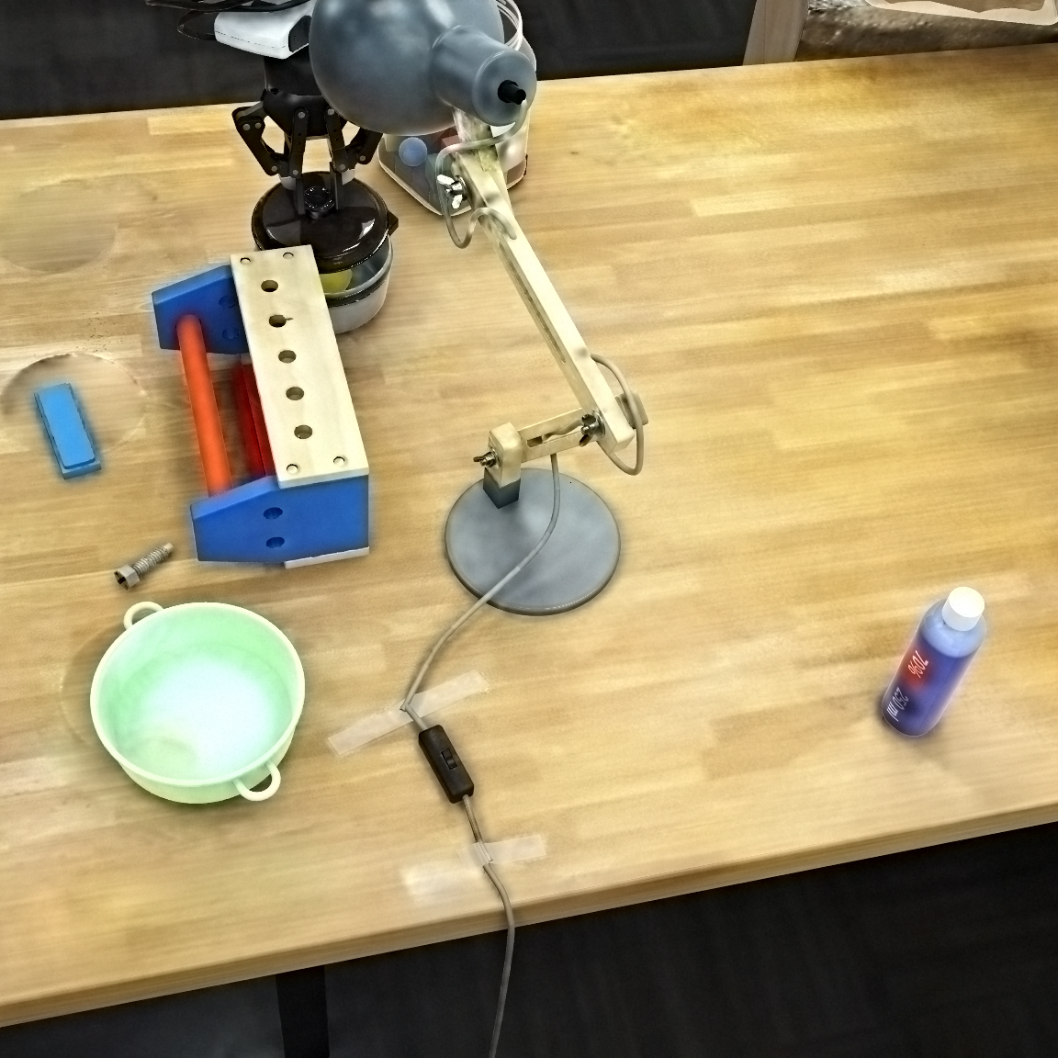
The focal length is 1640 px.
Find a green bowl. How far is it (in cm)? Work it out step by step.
Location: (174, 681)
Endpoints: (96, 670), (294, 730)
Size in the image = √((294 - 96)² + (730 - 670)²) = 207 px
Physical size ≈ 15.7 cm
Depth = focal length × physical size / size in the image = 1640 × 15.7 / 207 = 124.4 cm
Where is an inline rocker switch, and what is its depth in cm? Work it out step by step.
Location: (457, 777)
Endpoints: (427, 729), (463, 796)
Size in the image = √((463 - 427)² + (796 - 729)²) = 76 px
Physical size ≈ 6.0 cm
Depth = focal length × physical size / size in the image = 1640 × 6.0 / 76 = 129.5 cm
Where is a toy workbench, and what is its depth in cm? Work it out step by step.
Location: (245, 300)
Endpoints: (236, 253), (293, 567)
Size in the image = √((293 - 236)² + (567 - 253)²) = 319 px
Physical size ≈ 27.5 cm
Depth = focal length × physical size / size in the image = 1640 × 27.5 / 319 = 141.4 cm
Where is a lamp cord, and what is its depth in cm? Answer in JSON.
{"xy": [552, 523], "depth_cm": 133.9}
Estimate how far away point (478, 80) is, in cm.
115.6
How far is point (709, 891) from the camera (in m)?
2.037
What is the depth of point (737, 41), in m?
3.084
